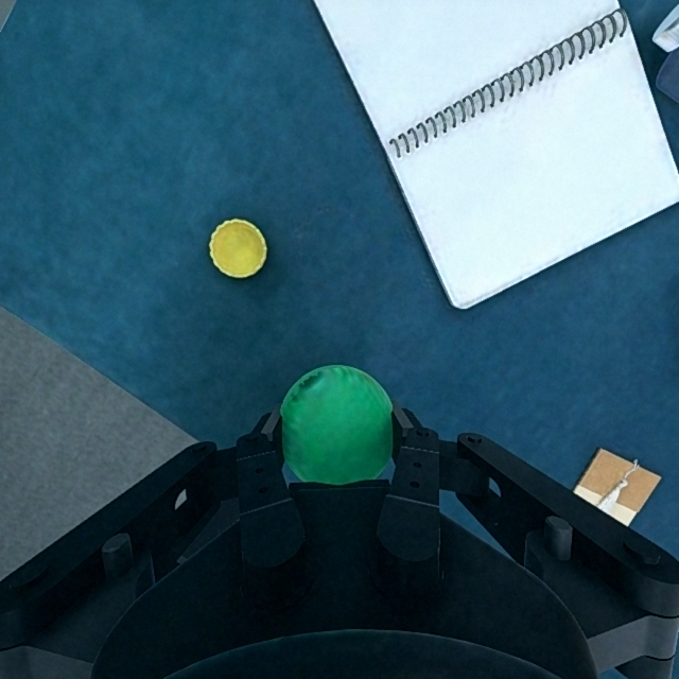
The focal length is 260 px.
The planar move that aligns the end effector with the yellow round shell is 8.7 cm to the left and 12.5 cm up.
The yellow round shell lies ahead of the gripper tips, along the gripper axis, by 10.5 cm.
